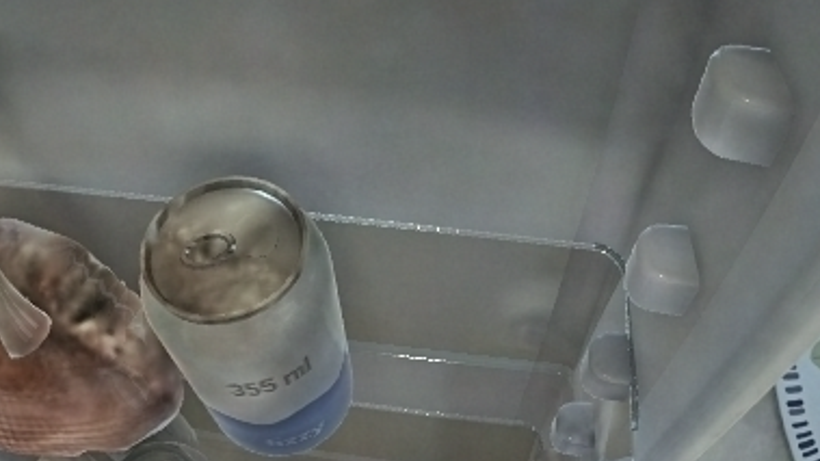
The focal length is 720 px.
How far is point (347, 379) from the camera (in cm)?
29.1
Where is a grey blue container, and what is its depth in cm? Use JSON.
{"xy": [256, 286], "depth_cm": 21.3}
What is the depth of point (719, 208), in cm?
15.9
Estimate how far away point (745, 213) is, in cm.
14.4
